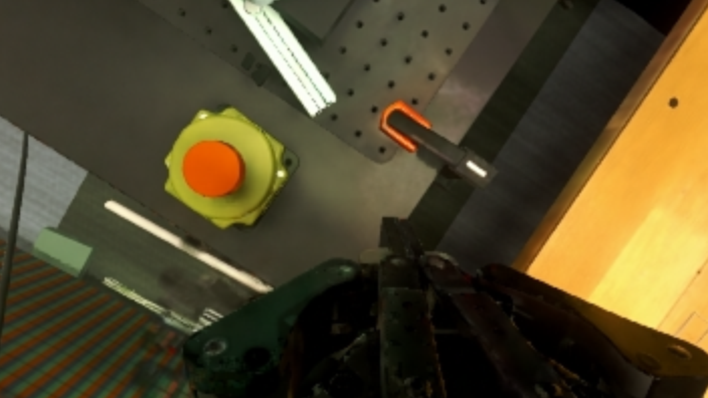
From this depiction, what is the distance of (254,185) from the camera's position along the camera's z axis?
287 millimetres

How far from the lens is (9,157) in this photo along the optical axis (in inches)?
43.43

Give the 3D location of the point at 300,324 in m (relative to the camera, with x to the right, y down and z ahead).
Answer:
(-0.014, 0.033, 0.098)

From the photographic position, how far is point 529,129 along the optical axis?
4.088 feet

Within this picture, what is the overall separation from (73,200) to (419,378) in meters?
1.369

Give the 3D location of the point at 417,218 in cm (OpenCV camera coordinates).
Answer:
(19.7, 6.6, 123.4)

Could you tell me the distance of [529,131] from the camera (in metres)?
1.247

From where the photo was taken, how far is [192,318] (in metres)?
1.190

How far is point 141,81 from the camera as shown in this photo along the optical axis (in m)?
0.333

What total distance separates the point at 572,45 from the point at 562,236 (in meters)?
1.110

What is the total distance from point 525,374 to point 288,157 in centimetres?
29.1

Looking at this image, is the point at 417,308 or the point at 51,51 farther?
the point at 51,51

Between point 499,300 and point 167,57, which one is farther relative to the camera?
point 167,57

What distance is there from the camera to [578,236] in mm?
366

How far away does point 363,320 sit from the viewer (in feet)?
0.403

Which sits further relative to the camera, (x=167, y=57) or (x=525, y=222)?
(x=525, y=222)

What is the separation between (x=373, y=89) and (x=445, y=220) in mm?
957
